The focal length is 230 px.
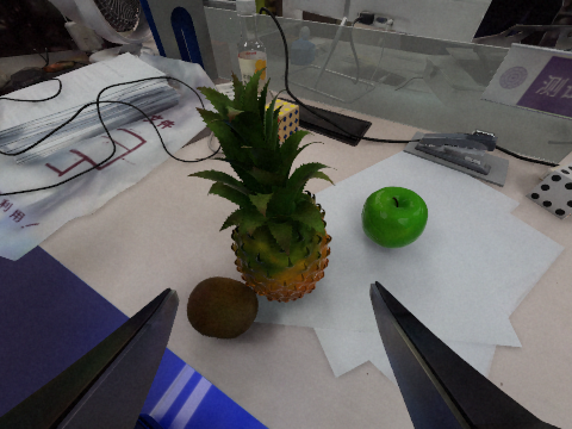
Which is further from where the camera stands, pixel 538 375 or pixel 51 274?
pixel 51 274

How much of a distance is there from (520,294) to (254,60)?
61.9cm

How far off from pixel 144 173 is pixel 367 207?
380mm

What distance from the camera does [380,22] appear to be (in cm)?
54.0

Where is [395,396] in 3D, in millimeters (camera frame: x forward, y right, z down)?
(207, 104, 171)

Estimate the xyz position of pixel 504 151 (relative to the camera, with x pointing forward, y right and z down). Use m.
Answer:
(0.433, 0.449, -0.127)

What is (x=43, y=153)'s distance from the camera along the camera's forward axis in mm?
431

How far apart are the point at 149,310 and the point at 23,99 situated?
64.3 cm

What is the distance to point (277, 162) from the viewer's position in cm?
13.7

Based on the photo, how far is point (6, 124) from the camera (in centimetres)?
42.7

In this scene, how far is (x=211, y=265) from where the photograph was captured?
0.996 ft

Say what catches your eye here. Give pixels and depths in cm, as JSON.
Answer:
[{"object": "pineapple", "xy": [293, 263], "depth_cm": 18.3}, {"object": "green apple", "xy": [392, 213], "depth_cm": 25.6}, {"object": "brown kiwi", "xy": [206, 310], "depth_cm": 21.4}, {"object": "desk sign", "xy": [529, 78], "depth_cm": 35.5}]

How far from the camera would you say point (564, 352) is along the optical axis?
0.219 meters

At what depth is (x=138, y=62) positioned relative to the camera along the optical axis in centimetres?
56.0

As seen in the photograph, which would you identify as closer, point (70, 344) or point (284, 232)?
point (284, 232)

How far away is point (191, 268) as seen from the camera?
302mm

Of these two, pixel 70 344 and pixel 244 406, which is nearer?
pixel 244 406

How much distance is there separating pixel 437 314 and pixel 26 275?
164.9cm
